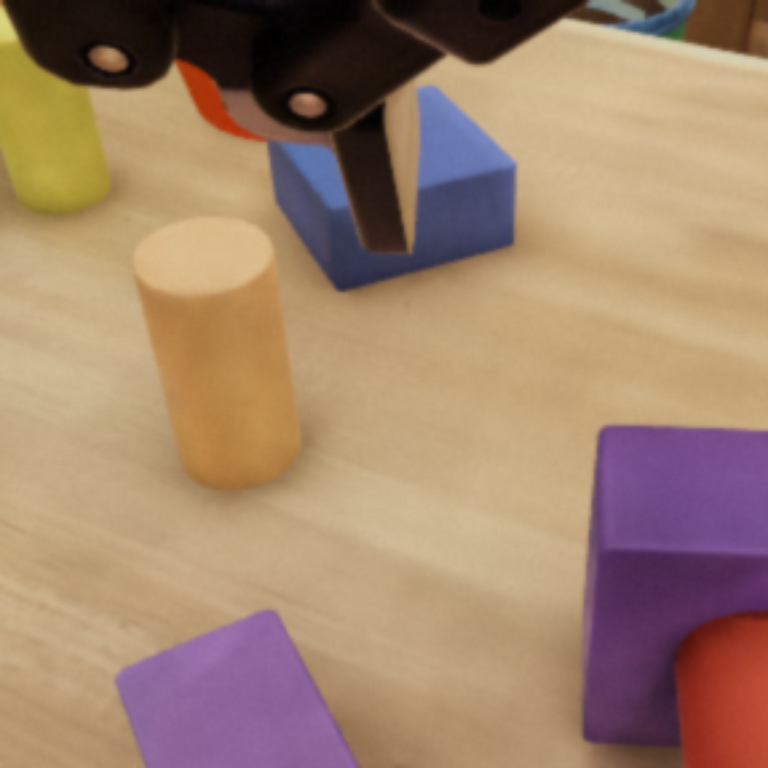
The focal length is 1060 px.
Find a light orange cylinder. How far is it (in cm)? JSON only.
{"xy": [202, 298], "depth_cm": 27.7}
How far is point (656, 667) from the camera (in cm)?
24.3
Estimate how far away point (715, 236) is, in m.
0.44
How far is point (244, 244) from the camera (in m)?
0.29
